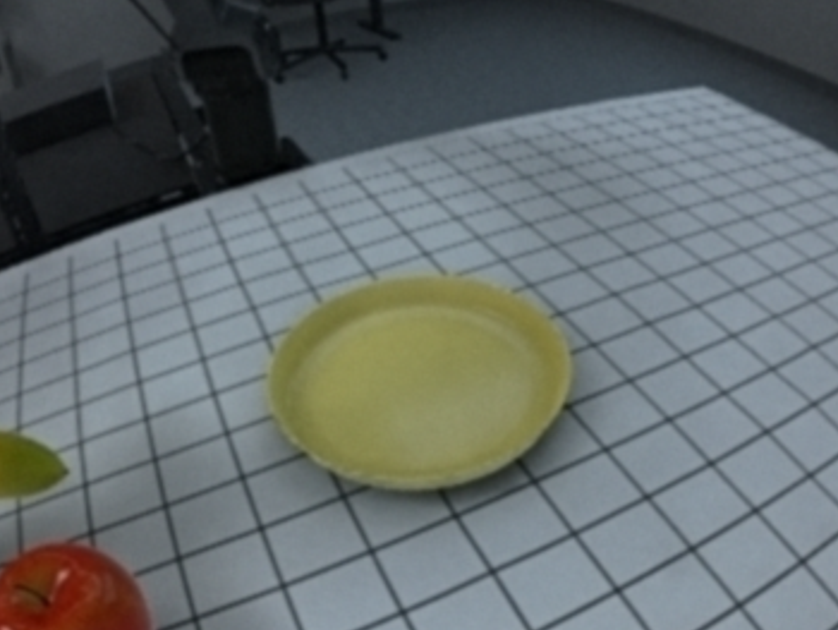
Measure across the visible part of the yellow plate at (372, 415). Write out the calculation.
True span ≈ 18.4 cm
Edge pixels: (265, 382), (569, 382)
Apparent span = 569 - 265 = 304 px
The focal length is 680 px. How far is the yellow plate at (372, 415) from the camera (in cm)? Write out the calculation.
Distance from the camera = focal length × true span / apparent span = 680 × 18.4 / 304 = 41.2 cm
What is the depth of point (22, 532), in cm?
36.0
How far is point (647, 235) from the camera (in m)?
0.538
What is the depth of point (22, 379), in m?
0.467
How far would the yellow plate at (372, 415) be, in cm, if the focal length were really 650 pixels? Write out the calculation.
Distance from the camera = focal length × true span / apparent span = 650 × 18.4 / 304 = 39.3 cm
